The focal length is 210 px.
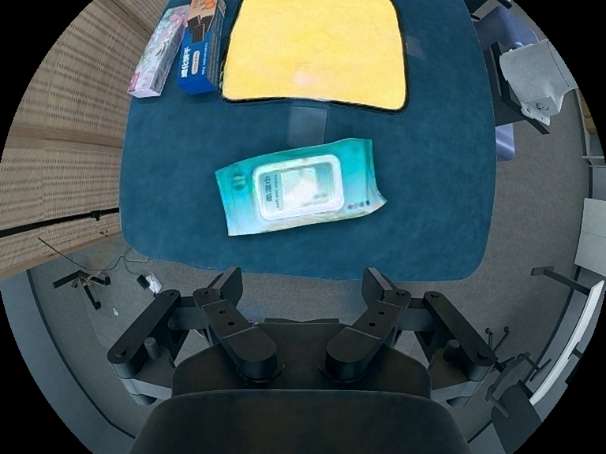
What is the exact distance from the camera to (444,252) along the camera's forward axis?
30.7 centimetres

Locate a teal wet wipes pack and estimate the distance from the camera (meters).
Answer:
[262, 192], 0.243 meters

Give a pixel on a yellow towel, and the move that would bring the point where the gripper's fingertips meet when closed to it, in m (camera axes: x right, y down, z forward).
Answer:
[270, 33], offset (-0.052, -0.349, 0.091)

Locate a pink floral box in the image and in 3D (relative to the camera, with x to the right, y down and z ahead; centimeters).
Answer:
(145,73), at (-26.2, -25.5, 21.9)

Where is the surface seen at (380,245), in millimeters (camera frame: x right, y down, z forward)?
(116, 28, 304)

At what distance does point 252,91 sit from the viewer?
26.1cm

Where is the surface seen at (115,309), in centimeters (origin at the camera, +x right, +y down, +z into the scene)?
(-153.5, 67.5, 117.3)

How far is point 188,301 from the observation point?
0.314 ft

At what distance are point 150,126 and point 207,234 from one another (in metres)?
0.218

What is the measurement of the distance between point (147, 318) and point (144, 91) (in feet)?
1.211

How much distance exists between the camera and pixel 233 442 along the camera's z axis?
0.047 feet

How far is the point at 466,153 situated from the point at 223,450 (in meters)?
0.421

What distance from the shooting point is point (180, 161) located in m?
0.282

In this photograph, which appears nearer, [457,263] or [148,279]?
[457,263]

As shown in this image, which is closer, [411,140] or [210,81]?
[210,81]

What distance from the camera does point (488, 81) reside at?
0.245 meters

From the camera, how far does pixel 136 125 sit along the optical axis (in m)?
0.268

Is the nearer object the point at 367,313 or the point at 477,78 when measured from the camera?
the point at 367,313

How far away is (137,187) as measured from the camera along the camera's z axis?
288 mm

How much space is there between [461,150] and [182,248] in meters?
0.493
